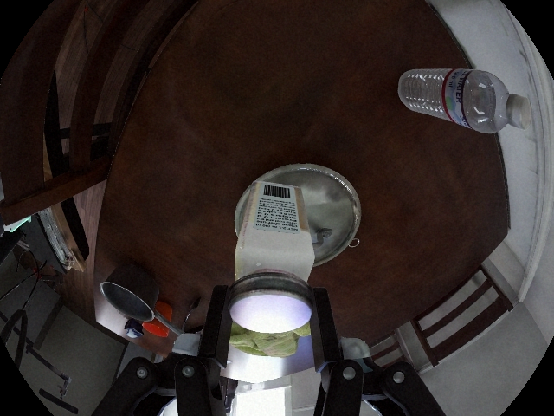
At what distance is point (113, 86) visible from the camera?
2.610ft

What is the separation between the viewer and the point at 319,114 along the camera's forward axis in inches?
10.38

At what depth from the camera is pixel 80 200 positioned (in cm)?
115.8

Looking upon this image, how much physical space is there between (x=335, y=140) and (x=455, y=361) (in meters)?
1.306

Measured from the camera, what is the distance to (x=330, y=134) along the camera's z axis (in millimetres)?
278

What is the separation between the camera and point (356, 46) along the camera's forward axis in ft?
0.690

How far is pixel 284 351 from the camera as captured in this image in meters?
0.542

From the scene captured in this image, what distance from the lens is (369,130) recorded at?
27.3cm

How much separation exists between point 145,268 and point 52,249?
317 millimetres

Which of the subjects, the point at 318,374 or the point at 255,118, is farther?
the point at 318,374

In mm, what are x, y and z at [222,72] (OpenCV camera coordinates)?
(-71, -178, 231)

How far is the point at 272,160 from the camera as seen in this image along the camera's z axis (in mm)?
298

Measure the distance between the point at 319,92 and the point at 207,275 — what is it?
1.328 ft

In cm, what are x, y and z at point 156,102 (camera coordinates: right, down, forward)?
(-17.5, -15.3, 24.4)

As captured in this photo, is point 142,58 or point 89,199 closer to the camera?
point 142,58

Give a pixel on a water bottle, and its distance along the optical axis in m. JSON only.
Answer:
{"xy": [431, 90], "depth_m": 0.163}

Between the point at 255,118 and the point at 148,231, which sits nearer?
the point at 255,118

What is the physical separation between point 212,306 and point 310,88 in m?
0.268

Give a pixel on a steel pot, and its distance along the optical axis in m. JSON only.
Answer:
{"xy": [132, 282], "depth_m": 0.363}

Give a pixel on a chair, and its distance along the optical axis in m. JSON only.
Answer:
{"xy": [39, 196], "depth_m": 0.169}
